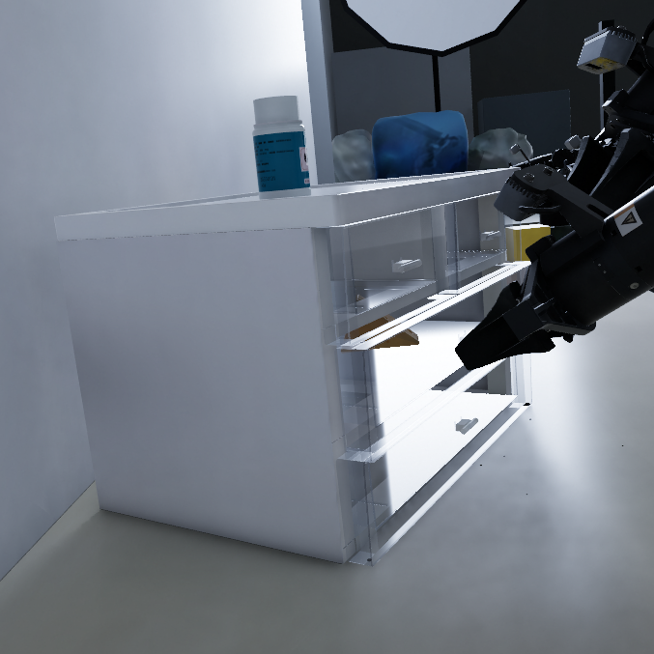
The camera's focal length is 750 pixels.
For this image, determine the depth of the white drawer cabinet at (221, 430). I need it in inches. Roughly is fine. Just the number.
20

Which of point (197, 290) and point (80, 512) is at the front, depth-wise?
point (197, 290)

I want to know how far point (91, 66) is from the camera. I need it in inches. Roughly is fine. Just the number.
29

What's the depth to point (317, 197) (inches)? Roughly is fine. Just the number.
17

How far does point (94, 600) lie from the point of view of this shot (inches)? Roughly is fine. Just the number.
18

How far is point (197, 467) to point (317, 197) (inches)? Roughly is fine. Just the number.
9

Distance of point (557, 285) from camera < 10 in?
no

